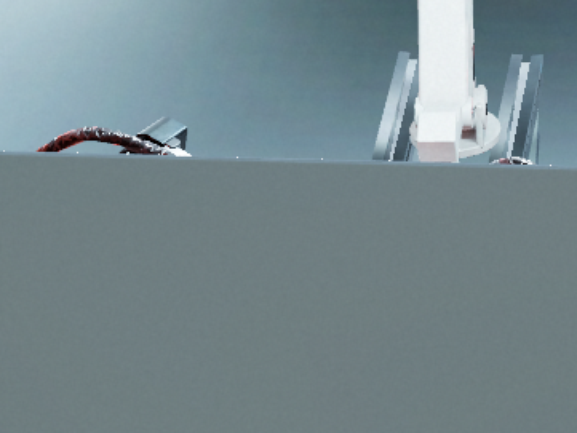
Is distance camera to pixel x=401, y=291 smaller than 1 meter?
(a) Yes
(b) No
Answer:
b
Range to pixel x=424, y=224?
(a) 4.12 meters
(b) 7.03 meters
(c) 1.41 meters
(d) 2.41 meters
Answer:
d
what is distance of pixel x=151, y=269 to the camera
(a) 1.39 meters
(b) 2.45 meters
(c) 4.32 meters
(d) 0.79 meters
Answer:
b
From this vantage point, how far off is pixel x=88, y=425?
(a) 1.78 meters
(b) 2.51 meters
(c) 3.54 meters
(d) 1.27 meters
Answer:
b
